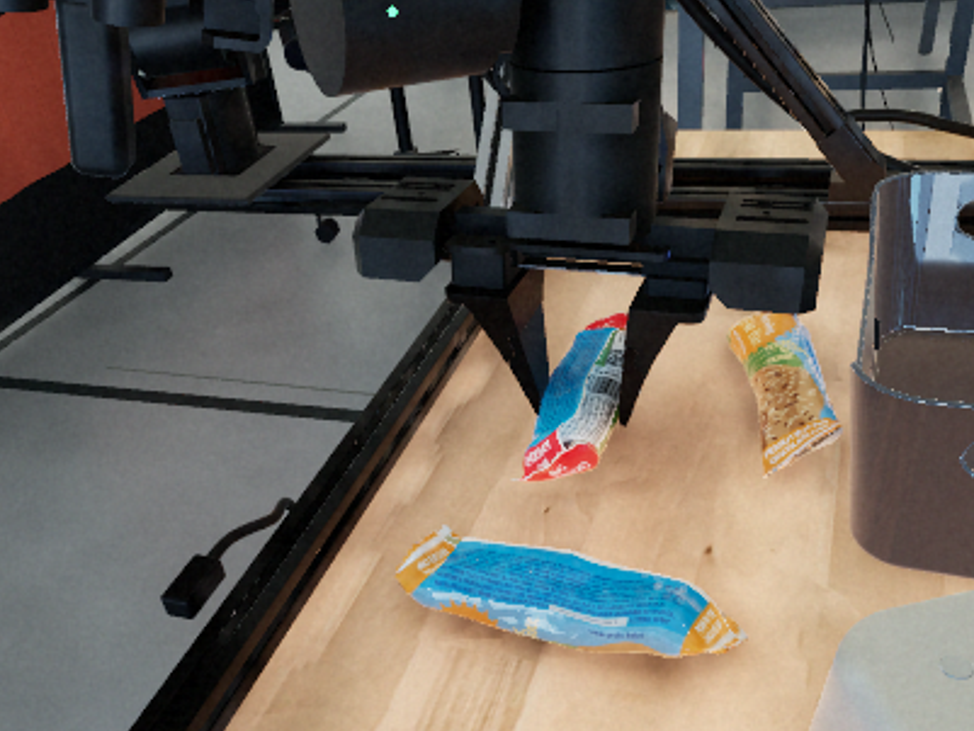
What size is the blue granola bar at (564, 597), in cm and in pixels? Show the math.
True size ≈ 12.3 cm
Edges: (408, 556), (737, 643)
Apparent size = sqrt((737 - 408)^2 + (643 - 556)^2) = 340 px
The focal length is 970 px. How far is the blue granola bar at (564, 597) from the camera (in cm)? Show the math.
Depth = focal length * true size / apparent size = 970 * 12.3 / 340 = 35.1 cm
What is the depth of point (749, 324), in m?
0.488
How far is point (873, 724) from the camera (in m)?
0.220
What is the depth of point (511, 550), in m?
0.362
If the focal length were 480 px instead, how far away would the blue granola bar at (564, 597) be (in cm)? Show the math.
Depth = focal length * true size / apparent size = 480 * 12.3 / 340 = 17.4 cm
